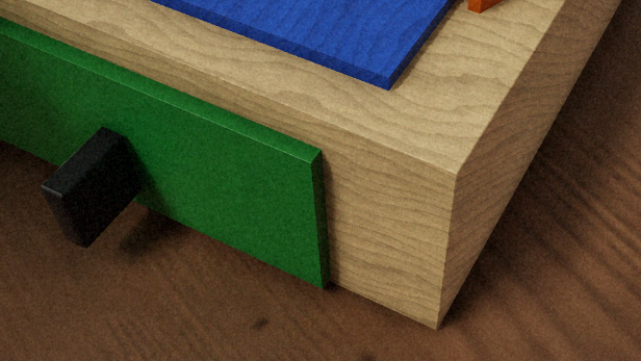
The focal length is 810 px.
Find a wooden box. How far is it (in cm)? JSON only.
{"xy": [403, 237], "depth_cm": 23.7}
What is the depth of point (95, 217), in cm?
26.0
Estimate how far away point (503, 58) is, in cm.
23.0
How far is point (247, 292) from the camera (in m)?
0.276
